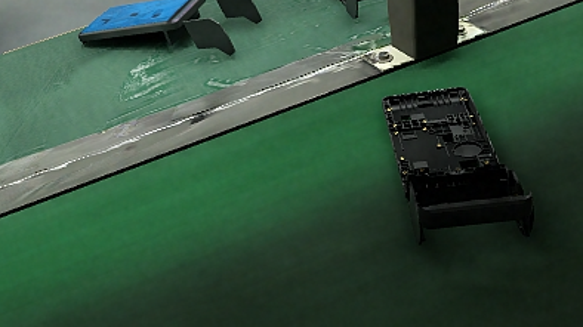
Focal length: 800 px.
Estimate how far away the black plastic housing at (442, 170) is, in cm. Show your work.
Real span ≈ 7.9 cm
Edge pixels: (401, 181), (496, 156)
Apparent span = √((496 - 401)² + (181 - 156)²) = 98 px
Distance = focal length · real span / apparent span = 800 · 7.9 / 98 = 64.5 cm
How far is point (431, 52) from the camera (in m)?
0.783
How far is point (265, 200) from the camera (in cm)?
65.5
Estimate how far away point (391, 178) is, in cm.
64.8
